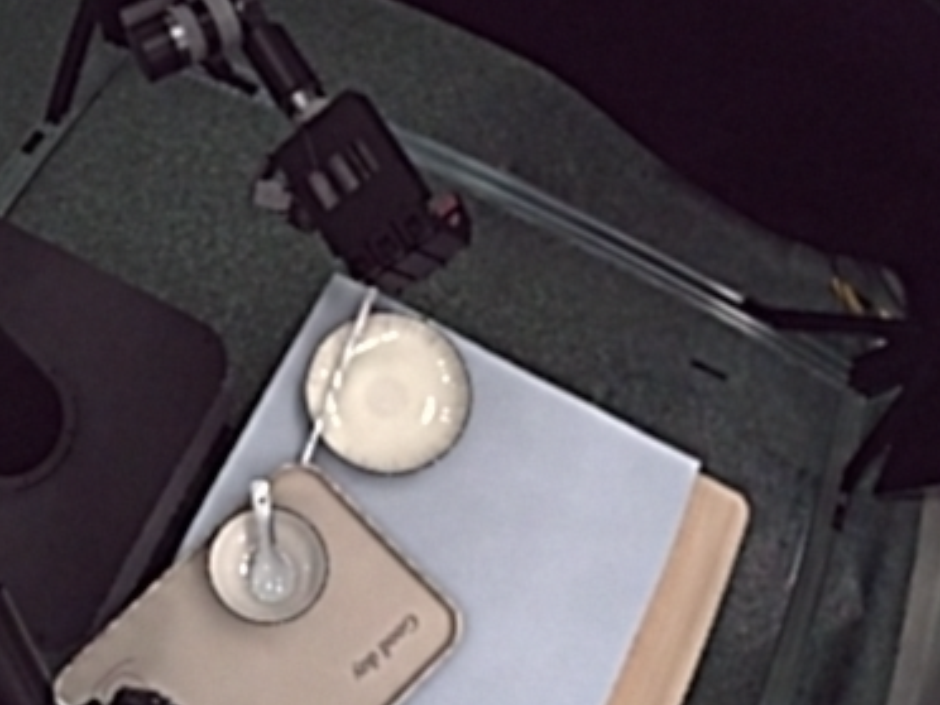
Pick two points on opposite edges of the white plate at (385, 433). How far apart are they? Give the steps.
Real size ≈ 17.7 cm
Edges: (373, 472), (434, 325)
Size in the image = √((434 − 373)² + (472 − 325)²) = 159 px
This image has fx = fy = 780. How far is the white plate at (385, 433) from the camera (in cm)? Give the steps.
Distance = focal length × real size ÷ size in the image = 780 × 17.7 ÷ 159 = 86.8 cm
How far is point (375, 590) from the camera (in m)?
0.80
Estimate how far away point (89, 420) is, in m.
1.05
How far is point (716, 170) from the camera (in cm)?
169.8
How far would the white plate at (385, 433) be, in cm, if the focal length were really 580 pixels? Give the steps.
Distance = focal length × real size ÷ size in the image = 580 × 17.7 ÷ 159 = 64.6 cm
